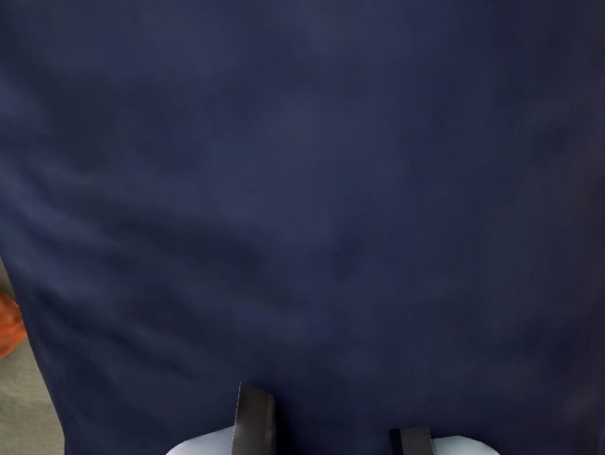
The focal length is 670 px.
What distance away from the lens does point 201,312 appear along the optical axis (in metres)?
0.12

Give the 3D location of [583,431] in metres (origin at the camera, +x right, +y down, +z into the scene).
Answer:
(0.056, 0.040, 0.134)

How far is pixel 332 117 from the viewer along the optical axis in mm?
94

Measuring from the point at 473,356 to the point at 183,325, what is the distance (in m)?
0.05

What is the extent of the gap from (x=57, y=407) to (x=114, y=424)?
0.03 m

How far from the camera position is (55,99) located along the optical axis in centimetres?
10.5

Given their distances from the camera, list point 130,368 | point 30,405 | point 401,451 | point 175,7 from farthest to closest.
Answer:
point 30,405 > point 130,368 > point 401,451 > point 175,7

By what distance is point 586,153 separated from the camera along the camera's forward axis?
4.14 inches

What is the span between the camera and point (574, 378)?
12.5cm

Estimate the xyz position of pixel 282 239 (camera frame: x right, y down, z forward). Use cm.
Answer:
(-0.3, 0.2, 10.5)

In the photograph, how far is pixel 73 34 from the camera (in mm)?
96

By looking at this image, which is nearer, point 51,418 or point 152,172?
point 152,172

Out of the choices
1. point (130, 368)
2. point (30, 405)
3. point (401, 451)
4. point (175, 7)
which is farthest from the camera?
point (30, 405)

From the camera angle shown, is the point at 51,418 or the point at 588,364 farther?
the point at 51,418

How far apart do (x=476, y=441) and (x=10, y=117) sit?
98 millimetres

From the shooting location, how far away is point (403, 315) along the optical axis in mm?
108

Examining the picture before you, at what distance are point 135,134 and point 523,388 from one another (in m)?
0.08

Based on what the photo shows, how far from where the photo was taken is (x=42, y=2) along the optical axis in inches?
3.74

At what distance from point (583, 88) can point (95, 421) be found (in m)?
0.13

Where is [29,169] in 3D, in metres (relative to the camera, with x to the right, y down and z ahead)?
(-0.050, -0.011, 0.123)

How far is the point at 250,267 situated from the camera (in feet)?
0.36

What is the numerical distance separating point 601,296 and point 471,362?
29 millimetres

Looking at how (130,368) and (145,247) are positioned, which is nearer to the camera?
(145,247)
